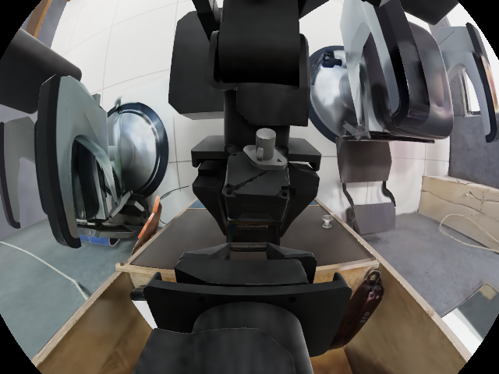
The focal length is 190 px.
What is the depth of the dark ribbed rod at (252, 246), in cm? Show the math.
True size ~ 3.4 cm
Opposite edges: (230, 246), (266, 246)
Size in the image = 266 - 230 = 36 px
Depth = focal length * true size / size in the image = 190 * 3.4 / 36 = 17.9 cm
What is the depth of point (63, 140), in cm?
34.1
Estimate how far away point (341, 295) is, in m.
0.075
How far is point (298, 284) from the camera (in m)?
0.079
